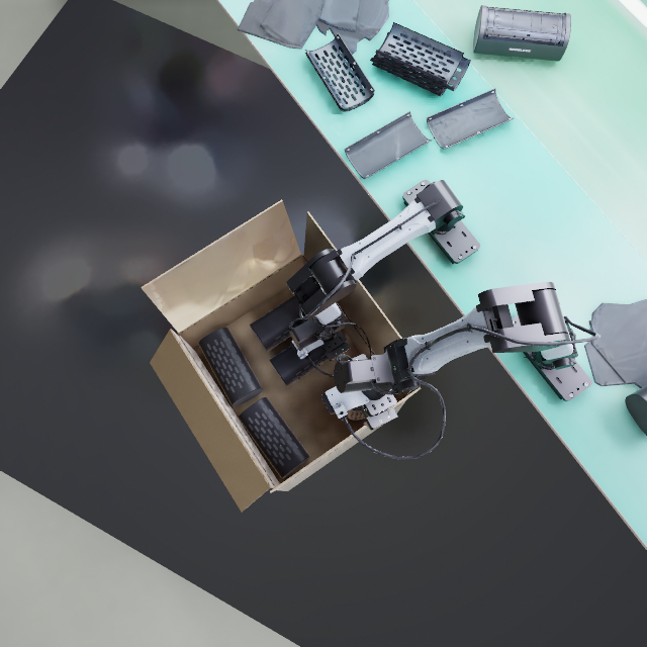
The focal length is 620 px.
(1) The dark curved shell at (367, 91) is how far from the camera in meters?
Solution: 1.45
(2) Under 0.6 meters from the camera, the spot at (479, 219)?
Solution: no
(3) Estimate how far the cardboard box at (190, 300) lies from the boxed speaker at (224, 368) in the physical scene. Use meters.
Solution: 0.23
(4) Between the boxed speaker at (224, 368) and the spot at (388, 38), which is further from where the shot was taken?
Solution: boxed speaker at (224, 368)
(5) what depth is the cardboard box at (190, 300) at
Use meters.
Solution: 1.59
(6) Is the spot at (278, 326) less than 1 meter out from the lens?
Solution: no
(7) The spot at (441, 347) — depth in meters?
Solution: 0.98
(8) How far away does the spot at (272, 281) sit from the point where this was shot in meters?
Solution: 1.75
